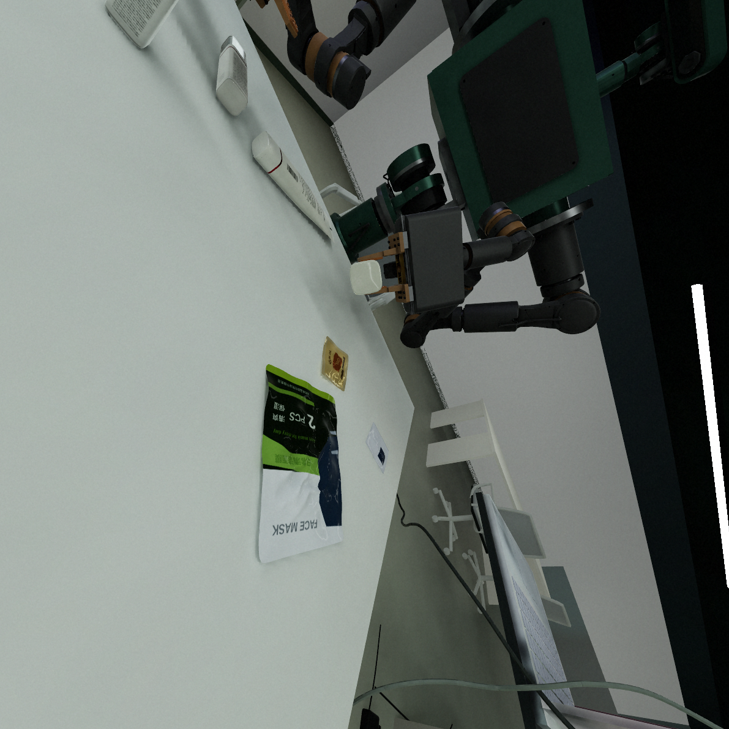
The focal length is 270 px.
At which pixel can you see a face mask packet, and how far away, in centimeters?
(296, 461), 25.1 centimeters

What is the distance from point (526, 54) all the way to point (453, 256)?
41.0cm

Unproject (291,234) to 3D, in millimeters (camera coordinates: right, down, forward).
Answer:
(-106, -187, 403)

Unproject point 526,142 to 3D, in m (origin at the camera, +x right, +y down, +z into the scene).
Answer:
(0.307, -0.418, 0.544)

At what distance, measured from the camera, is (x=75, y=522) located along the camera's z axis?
0.121 m

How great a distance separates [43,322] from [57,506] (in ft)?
0.296

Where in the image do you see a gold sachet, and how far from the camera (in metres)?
[335, 363], 0.382 metres

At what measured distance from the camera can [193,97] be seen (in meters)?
0.306

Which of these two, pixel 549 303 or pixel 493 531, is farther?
pixel 549 303

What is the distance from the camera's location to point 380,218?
27.34 inches

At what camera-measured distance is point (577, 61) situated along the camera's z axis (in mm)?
497

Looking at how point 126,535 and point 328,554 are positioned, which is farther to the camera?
point 328,554

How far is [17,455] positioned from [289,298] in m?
0.266

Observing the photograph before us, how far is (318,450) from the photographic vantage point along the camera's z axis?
28.4 cm

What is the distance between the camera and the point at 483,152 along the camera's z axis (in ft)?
1.859

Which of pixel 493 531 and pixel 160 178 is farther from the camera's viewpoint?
pixel 493 531

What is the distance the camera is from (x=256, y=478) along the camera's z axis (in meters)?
0.213

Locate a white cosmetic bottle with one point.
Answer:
(230, 69)

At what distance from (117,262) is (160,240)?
4.4 cm

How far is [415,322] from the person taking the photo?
0.690m
